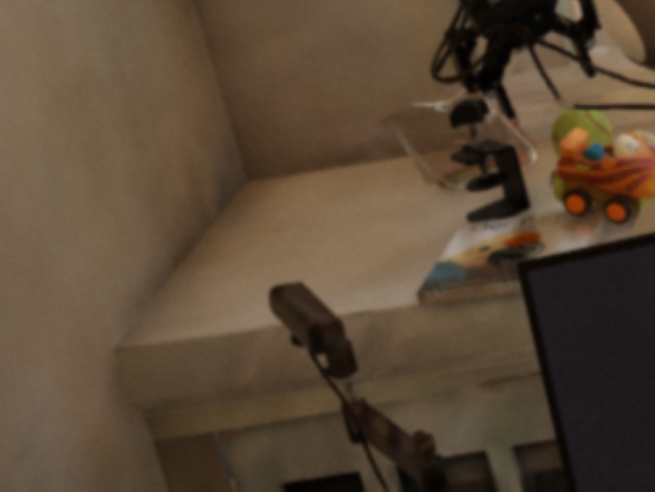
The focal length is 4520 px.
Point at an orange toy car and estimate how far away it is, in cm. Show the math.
Location: (618, 176)
Endpoints: (605, 216), (621, 136)
Apparent size = √((621 − 605)² + (216 − 136)²) = 82 px
True size ≈ 8.2 cm
Distance from the camera = focal length × true size ÷ apparent size = 4520 × 8.2 ÷ 82 = 452.0 cm
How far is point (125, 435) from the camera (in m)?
4.487
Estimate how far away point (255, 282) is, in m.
4.588
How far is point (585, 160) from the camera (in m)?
4.495
